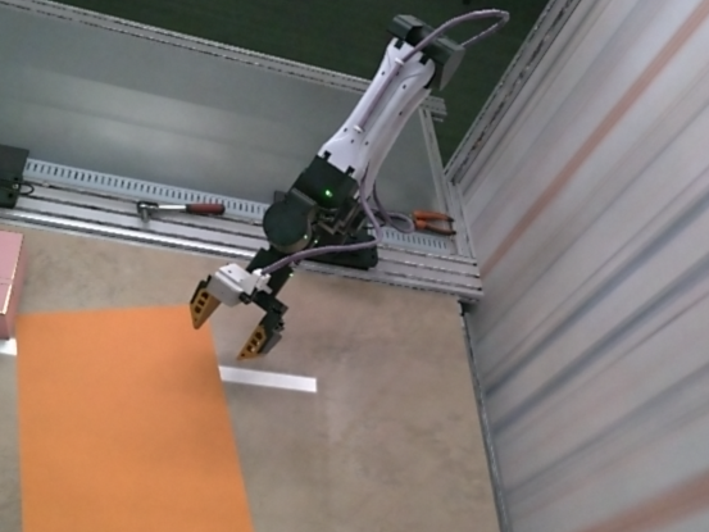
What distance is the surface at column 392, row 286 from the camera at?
about 116.6cm
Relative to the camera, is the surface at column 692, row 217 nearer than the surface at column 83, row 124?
yes
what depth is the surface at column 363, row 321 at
about 109.2cm
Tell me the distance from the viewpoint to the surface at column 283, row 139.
about 131.4cm
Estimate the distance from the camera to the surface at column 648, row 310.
about 84.2cm
